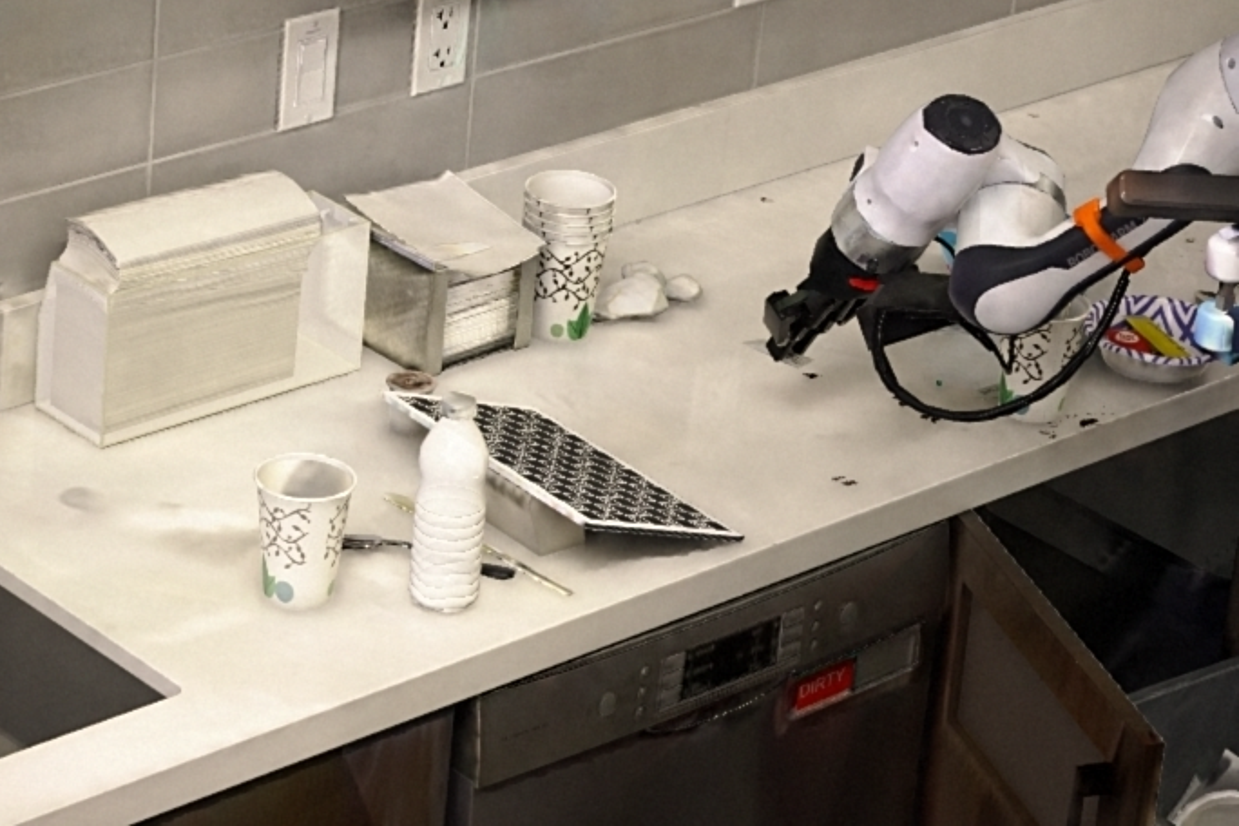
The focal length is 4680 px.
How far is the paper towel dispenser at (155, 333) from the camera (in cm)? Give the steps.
Actual span ~ 32.6 cm
Edge pixels: (36, 366), (365, 276)
Span in pixels = sqrt((365 - 36)**2 + (366 - 276)**2) = 341 px
Distance from the camera = focal length * actual span / span in pixels = 4680 * 32.6 / 341 = 447.4 cm
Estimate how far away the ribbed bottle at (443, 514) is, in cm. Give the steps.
Actual span ~ 6.0 cm
Edge pixels: (415, 512), (485, 517)
Span in pixels = sqrt((485 - 415)**2 + (517 - 512)**2) = 70 px
Distance from the camera = focal length * actual span / span in pixels = 4680 * 6.0 / 70 = 401.1 cm
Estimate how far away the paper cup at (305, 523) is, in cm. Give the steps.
Actual span ~ 13.5 cm
Edge pixels: (305, 452), (305, 610)
Span in pixels = 610 - 452 = 158 px
Distance from the camera = focal length * actual span / span in pixels = 4680 * 13.5 / 158 = 399.9 cm
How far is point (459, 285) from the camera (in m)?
4.43
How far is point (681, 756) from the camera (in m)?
4.20
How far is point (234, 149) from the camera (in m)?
4.40
